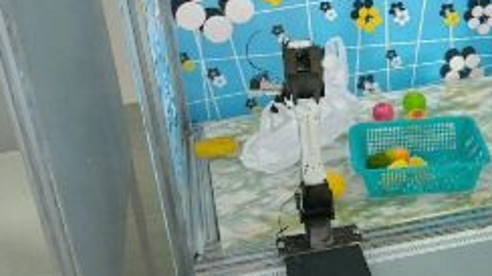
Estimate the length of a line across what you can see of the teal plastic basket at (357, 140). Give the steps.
Actual span ≈ 36.0 cm
Edges: (351, 161), (489, 151)
Span in pixels = √((489 − 351)² + (161 − 151)²) = 138 px
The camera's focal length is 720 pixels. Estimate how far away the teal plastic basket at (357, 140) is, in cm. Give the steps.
Depth = focal length × actual span / span in pixels = 720 × 36.0 / 138 = 187.8 cm
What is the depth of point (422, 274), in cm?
160.9
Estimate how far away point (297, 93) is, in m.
1.666
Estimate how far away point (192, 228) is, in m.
1.923
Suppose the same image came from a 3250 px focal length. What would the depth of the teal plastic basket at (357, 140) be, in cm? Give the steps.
Depth = focal length × actual span / span in pixels = 3250 × 36.0 / 138 = 847.8 cm
